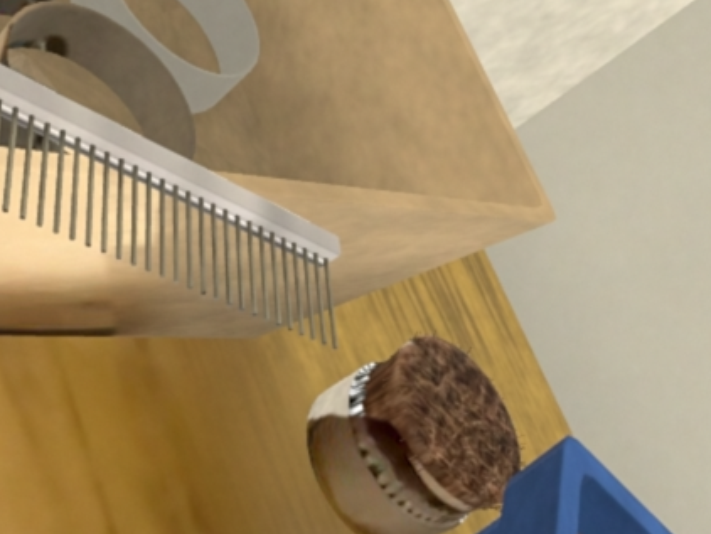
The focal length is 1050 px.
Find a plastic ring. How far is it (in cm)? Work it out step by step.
Pixel: (171, 106)
Edge pixels: (12, 19), (190, 110)
Size in pixels = √((190 − 12)² + (110 − 19)²) = 200 px
Real size ≈ 7.8 cm
Distance from the camera = focal length × real size / size in pixels = 1050 × 7.8 / 200 = 41.0 cm
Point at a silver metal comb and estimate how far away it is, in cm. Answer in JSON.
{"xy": [292, 234], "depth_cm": 21.6}
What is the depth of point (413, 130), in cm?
45.1
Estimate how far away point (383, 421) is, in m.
0.469
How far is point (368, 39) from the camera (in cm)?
46.7
